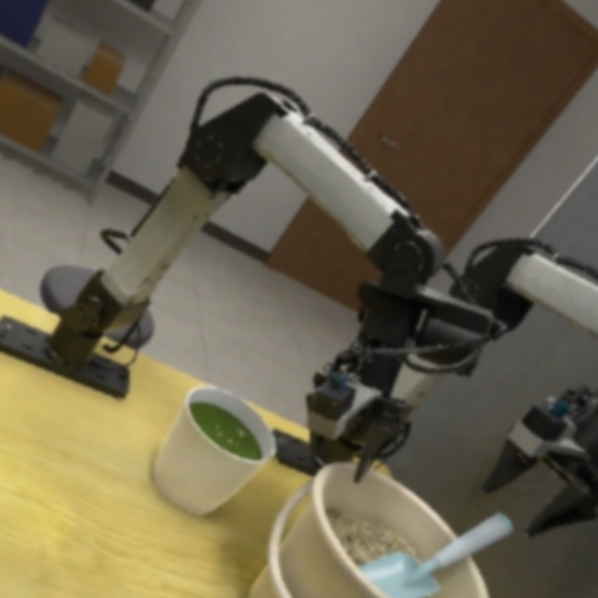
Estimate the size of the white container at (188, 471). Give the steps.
Real size: about 16.1 cm
Edge pixels: (162, 493), (249, 406)
Size in pixels = sqrt((249 - 162)^2 + (493 - 406)^2) = 123 px
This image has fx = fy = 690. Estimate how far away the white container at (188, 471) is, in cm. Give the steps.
Depth = focal length * real size / size in pixels = 690 * 16.1 / 123 = 90.3 cm
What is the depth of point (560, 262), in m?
0.883
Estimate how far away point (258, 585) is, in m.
0.786
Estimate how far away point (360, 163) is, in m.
0.744
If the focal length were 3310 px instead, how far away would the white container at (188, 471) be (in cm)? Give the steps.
Depth = focal length * real size / size in pixels = 3310 * 16.1 / 123 = 433.3 cm
